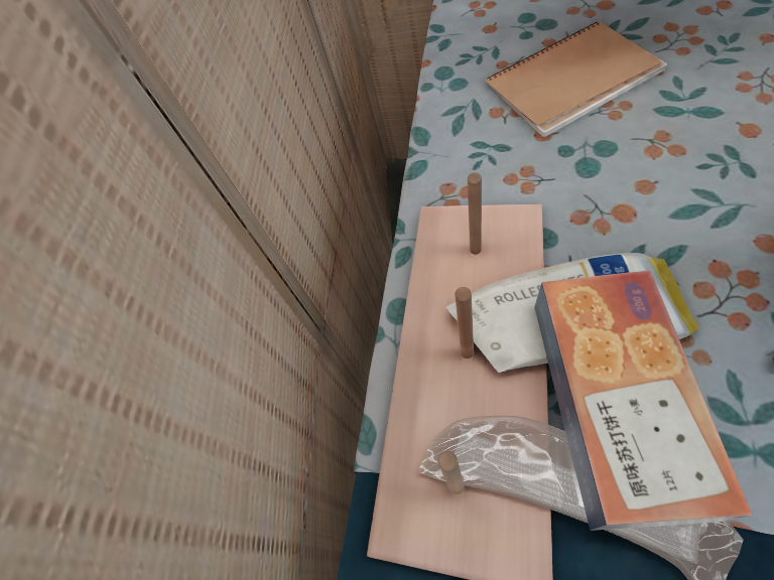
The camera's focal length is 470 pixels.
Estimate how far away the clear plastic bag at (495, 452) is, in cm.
39.6
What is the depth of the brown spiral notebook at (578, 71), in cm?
72.0
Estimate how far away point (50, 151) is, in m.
0.27
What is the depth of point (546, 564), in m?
0.38
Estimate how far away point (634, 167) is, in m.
0.59
